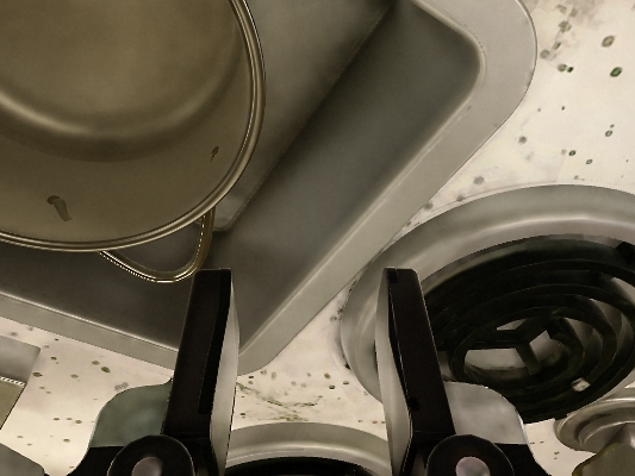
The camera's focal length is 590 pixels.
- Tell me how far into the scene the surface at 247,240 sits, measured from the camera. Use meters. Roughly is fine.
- roughly 0.26 m
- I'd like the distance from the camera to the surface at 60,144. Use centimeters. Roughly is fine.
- roughly 24 cm
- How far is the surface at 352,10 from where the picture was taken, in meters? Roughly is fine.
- roughly 0.22 m
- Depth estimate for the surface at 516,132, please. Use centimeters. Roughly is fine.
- roughly 18 cm
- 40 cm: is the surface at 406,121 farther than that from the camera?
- nope
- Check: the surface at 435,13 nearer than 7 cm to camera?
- nope
